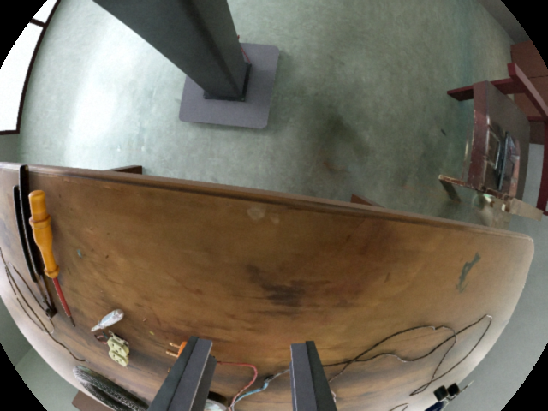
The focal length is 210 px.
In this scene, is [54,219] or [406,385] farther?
[406,385]

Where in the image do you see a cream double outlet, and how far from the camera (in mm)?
[122, 353], 192 mm

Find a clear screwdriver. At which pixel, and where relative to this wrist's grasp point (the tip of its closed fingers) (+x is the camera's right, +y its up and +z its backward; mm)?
(105, 320), offset (-204, -70, -88)

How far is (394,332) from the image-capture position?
20.3cm

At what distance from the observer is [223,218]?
0.160 metres

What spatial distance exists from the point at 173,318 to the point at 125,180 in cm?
15.0

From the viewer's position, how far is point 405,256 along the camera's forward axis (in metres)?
0.173

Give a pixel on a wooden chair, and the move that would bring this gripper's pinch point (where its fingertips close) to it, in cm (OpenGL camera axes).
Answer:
(491, 109), offset (104.4, 53.5, -44.0)

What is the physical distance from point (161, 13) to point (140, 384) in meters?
0.672

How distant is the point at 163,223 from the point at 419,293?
0.277m

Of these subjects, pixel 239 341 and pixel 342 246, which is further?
pixel 239 341

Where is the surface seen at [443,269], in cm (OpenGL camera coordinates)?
(19.5, -7.4, -18.1)

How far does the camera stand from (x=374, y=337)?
203mm

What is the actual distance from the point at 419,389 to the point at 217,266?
21.77 inches

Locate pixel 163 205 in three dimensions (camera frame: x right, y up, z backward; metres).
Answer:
(-0.091, 0.000, -0.157)

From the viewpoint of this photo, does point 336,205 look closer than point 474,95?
Yes

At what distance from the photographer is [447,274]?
0.602 feet

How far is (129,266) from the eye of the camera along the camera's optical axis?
172 mm

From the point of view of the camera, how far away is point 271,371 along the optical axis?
0.703ft

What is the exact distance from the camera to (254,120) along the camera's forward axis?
876 millimetres
